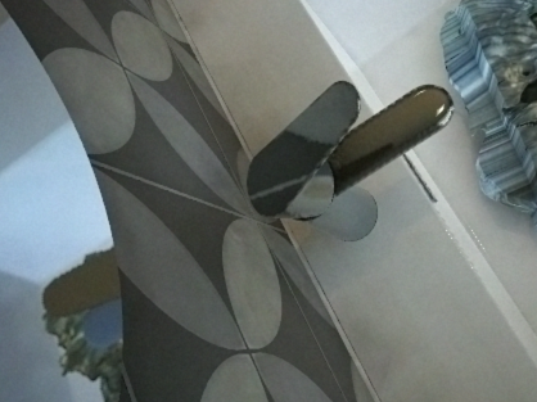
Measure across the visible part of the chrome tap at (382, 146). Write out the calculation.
Real size ≈ 13.4 cm
Opposite edges: (322, 231), (428, 84)
Apparent size = √((428 − 322)² + (231 − 84)²) = 181 px
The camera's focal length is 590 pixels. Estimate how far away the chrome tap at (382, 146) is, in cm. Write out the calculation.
Distance = focal length × real size ÷ apparent size = 590 × 13.4 ÷ 181 = 43.7 cm
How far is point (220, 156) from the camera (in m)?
0.50
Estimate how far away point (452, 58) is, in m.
0.59
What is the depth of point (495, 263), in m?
0.58
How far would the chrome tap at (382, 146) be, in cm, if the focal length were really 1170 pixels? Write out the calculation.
Distance = focal length × real size ÷ apparent size = 1170 × 13.4 ÷ 181 = 86.6 cm
